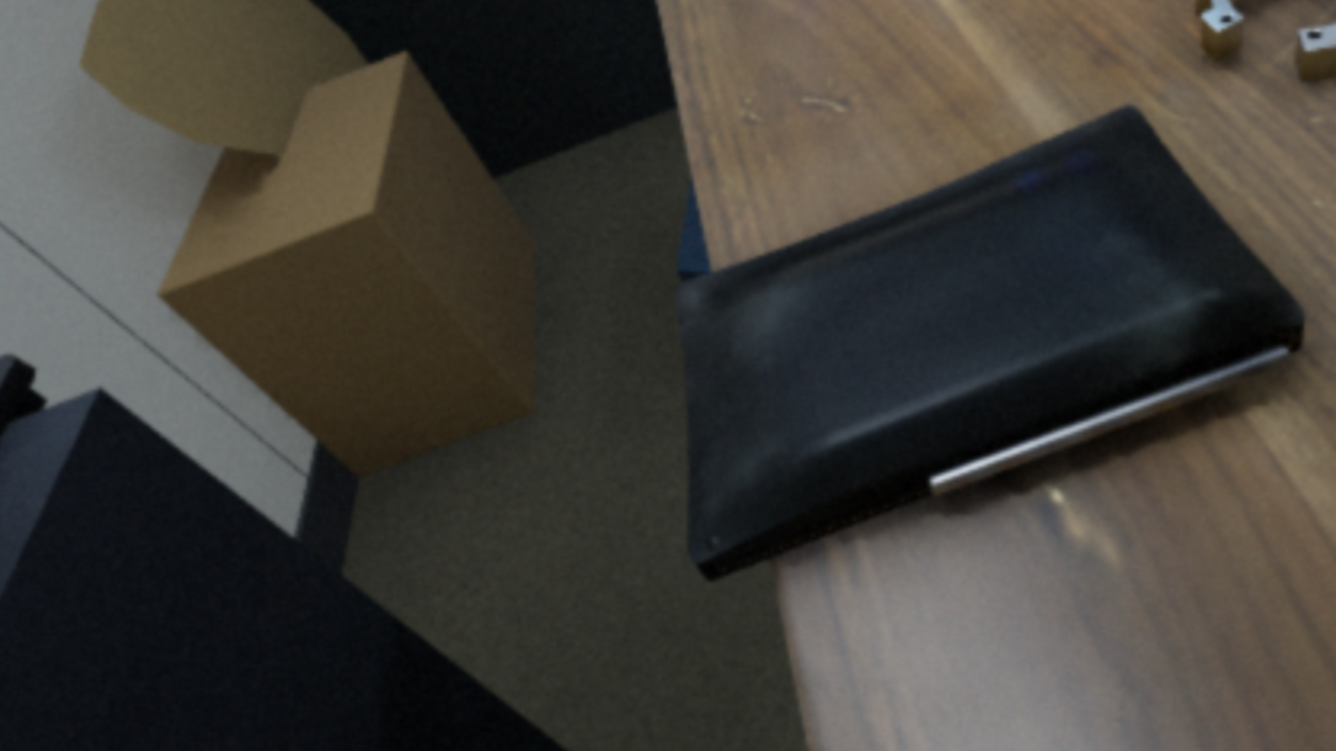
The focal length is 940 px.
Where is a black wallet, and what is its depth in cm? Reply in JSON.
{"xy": [938, 346], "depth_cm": 21.2}
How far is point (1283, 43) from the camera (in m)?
0.285
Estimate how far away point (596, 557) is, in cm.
128.9
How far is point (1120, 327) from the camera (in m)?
0.201
